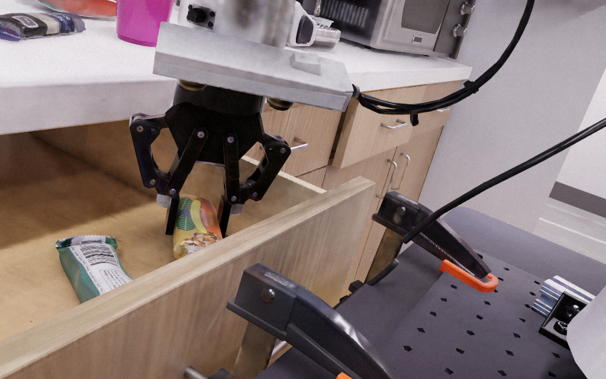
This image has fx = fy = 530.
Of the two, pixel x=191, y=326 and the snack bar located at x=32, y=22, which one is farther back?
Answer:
the snack bar located at x=32, y=22
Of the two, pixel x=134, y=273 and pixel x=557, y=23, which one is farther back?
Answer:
pixel x=557, y=23
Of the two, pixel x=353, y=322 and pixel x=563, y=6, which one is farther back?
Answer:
pixel x=563, y=6
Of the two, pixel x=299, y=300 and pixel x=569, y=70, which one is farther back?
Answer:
pixel x=569, y=70
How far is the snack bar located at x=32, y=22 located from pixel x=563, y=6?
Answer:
1.526m
